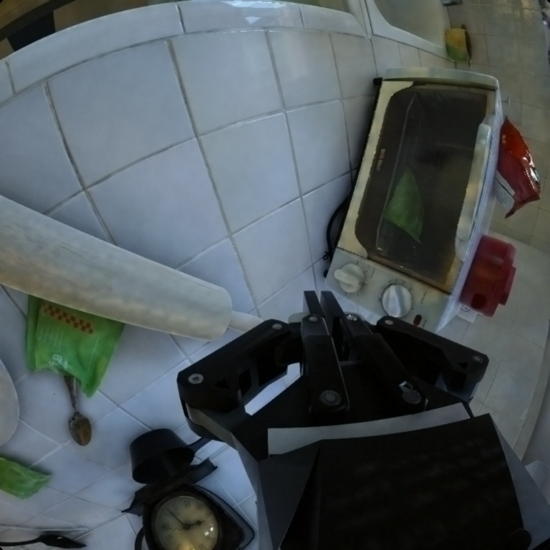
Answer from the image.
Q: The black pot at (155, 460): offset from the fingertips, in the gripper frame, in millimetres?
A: 213 mm to the left, then 298 mm down, then 51 mm forward
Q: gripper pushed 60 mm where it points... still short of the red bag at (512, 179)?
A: Yes
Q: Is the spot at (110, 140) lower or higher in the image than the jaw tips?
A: Higher
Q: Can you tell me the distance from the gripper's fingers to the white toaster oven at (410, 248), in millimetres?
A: 198 mm
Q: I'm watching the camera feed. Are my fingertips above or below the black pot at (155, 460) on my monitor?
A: Above
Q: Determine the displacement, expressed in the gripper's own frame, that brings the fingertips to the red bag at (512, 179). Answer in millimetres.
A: 305 mm to the right, then 121 mm up, then 118 mm forward
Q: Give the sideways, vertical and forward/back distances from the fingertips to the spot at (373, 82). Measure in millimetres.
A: 135 mm to the right, then 263 mm up, then 255 mm forward
